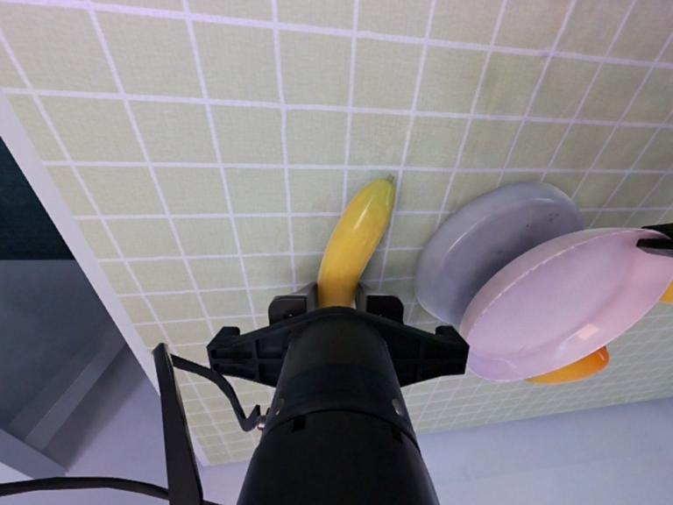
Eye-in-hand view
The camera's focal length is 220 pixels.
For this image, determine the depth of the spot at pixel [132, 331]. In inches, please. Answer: approx. 9.2 in
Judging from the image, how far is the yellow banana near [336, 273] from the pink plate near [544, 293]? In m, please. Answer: approx. 0.197 m
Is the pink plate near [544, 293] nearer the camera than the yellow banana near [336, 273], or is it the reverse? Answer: the yellow banana
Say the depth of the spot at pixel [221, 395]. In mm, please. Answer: approx. 315 mm
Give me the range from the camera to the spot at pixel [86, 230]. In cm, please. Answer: approx. 17.2 cm
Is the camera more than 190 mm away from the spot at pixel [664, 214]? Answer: yes
